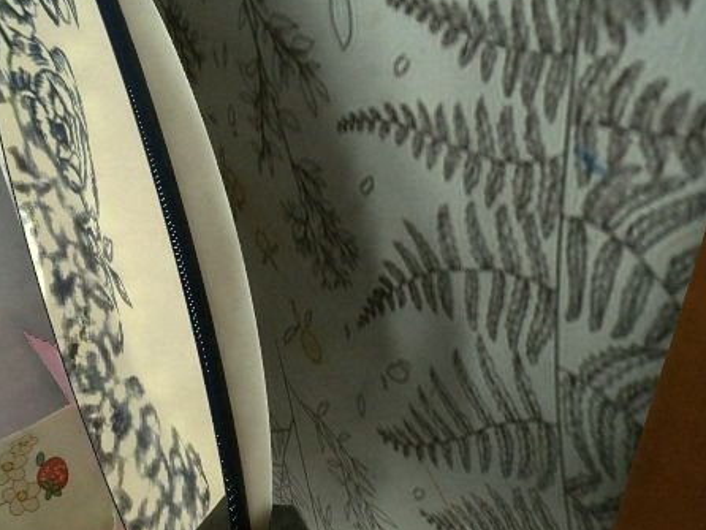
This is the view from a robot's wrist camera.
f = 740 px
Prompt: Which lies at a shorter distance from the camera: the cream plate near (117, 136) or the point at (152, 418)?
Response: The nearer one is the cream plate near (117, 136).

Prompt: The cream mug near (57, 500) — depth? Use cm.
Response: Roughly 42.4 centimeters from the viewpoint.

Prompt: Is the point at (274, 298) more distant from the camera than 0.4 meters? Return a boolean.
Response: False

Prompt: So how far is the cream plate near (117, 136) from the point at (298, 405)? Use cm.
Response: Roughly 8.5 centimeters in a straight line.

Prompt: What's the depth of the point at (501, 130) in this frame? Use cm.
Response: Depth: 10.3 centimeters.

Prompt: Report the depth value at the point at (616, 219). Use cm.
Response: Around 9.4 centimeters.

